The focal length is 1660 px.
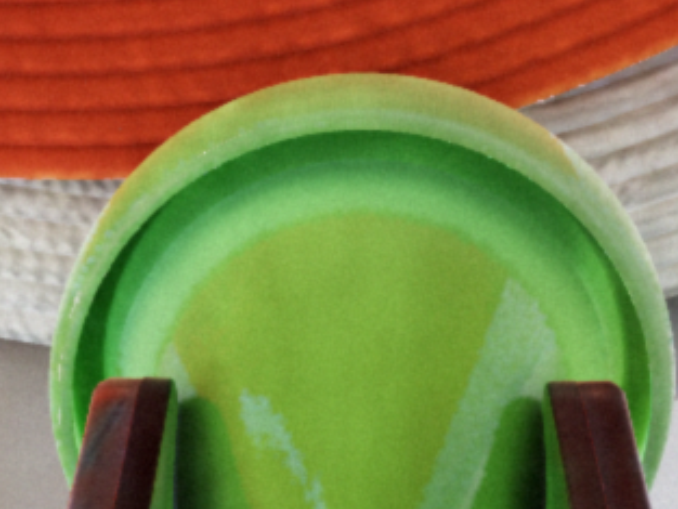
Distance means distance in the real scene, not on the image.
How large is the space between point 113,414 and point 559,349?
0.152ft

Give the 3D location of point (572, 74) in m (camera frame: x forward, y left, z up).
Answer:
(0.211, -0.030, 0.023)

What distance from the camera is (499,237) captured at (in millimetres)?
170

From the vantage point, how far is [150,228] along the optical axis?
0.606ft

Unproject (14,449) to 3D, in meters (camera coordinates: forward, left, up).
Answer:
(0.260, 0.051, -0.031)

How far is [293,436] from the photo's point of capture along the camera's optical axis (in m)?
0.142

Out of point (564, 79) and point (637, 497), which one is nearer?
point (637, 497)

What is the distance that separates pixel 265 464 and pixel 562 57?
8.9 cm

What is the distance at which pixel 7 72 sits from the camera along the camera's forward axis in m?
0.220

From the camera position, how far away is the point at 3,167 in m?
0.224

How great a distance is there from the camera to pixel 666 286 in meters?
0.239

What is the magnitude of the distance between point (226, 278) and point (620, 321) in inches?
1.94

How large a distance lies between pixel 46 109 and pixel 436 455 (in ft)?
0.326

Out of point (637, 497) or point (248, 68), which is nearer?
point (637, 497)

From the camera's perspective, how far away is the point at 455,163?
0.581ft

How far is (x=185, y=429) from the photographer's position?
6.10 inches

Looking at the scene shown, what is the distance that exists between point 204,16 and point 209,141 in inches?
1.81

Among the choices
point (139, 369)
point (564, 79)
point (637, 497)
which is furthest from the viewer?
point (564, 79)

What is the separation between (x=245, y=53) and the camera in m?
0.214

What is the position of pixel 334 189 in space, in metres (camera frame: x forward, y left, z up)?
(0.170, 0.000, 0.007)

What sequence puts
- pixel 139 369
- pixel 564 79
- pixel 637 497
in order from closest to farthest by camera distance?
pixel 637 497 < pixel 139 369 < pixel 564 79
